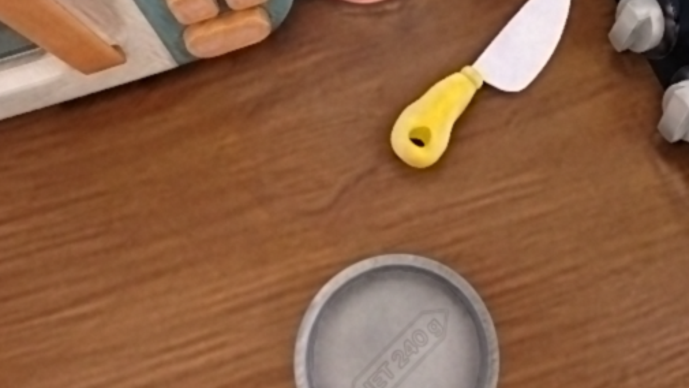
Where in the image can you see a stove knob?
(688, 108)

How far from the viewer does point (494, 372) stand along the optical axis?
0.541 ft

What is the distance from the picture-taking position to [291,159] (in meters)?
0.249

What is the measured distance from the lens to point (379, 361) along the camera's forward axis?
0.578 feet

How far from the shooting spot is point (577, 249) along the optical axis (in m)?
0.227

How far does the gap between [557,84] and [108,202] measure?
217 mm

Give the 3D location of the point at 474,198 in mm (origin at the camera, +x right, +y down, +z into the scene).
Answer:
(61, 2, 237)

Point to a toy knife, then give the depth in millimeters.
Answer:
(521,58), 246 millimeters

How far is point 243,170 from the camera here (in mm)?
250

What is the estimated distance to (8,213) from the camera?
255 mm

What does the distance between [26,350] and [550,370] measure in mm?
221

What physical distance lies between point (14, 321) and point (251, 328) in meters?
0.100

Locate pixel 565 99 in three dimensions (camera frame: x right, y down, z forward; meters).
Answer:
(0.108, -0.046, 0.244)

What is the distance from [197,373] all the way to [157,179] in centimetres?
8.8

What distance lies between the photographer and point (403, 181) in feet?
0.793

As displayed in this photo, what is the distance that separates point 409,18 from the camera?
0.860ft
